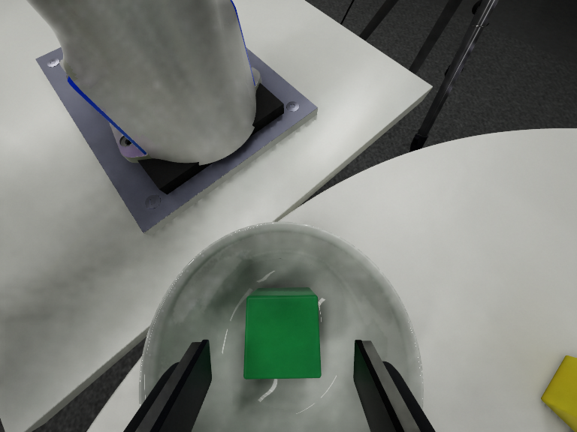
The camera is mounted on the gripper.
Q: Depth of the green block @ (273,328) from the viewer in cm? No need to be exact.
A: 13 cm.
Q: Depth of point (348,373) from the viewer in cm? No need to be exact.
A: 15 cm.
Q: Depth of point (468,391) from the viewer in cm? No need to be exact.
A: 17 cm.
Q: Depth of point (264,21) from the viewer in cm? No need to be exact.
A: 32 cm.
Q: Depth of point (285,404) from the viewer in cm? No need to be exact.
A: 15 cm.
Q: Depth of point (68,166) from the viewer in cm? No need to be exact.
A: 24 cm.
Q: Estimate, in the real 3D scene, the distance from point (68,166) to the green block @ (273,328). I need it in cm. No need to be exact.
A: 31 cm.
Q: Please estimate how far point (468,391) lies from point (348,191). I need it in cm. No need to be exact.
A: 21 cm.
